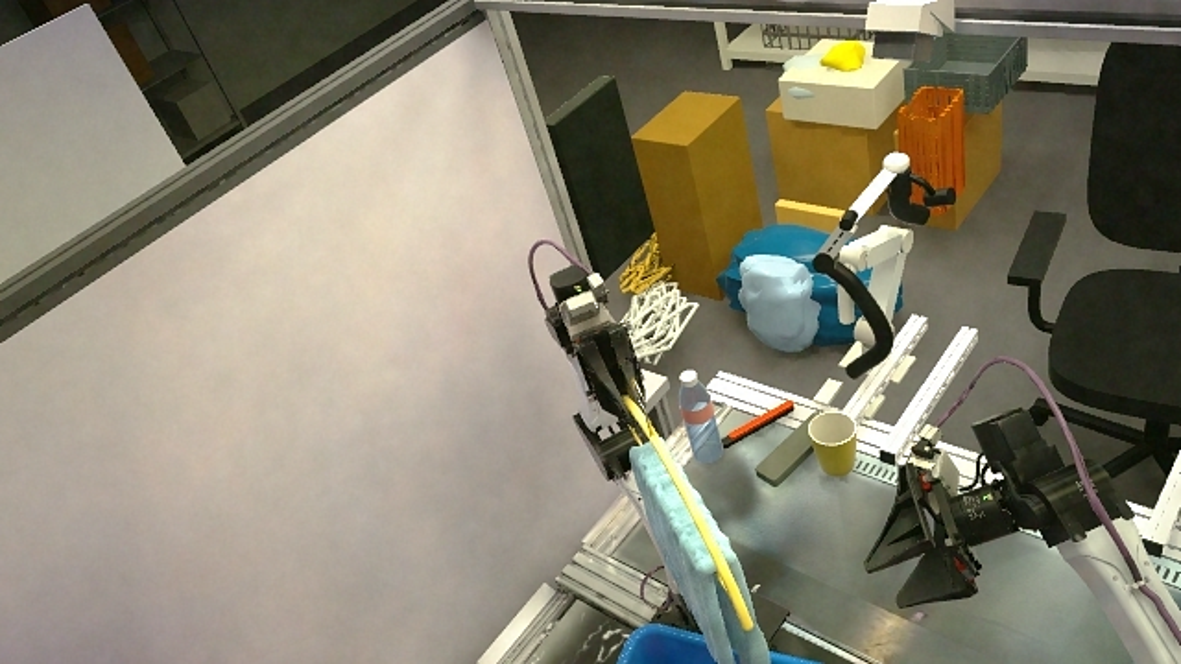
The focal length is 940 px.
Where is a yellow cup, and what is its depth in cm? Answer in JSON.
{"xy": [823, 430], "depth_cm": 173.6}
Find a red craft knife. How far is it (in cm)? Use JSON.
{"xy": [751, 426], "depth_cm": 184.5}
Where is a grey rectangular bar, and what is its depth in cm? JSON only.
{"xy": [792, 456], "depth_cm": 175.4}
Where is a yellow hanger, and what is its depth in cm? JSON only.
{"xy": [685, 495], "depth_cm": 102.1}
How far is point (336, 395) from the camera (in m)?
1.279
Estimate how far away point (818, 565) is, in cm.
159.3
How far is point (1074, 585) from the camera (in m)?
1.448
